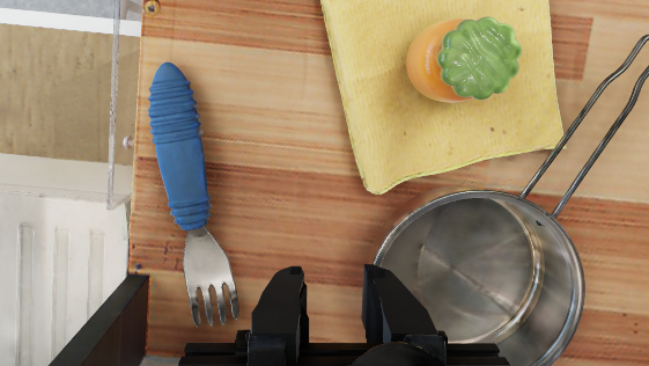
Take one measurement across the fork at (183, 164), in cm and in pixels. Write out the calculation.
Real size ≈ 12.5 cm
Edge pixels: (162, 63), (211, 297)
Size in the image = √((211 − 162)² + (297 − 63)²) = 239 px
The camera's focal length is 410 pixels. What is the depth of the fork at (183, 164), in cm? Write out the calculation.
Depth = focal length × real size / size in the image = 410 × 12.5 / 239 = 21.4 cm
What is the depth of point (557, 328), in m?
0.196
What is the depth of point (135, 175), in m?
0.213
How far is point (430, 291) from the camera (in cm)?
21.9
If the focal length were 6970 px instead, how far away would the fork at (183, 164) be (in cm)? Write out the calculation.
Depth = focal length × real size / size in the image = 6970 × 12.5 / 239 = 364.5 cm
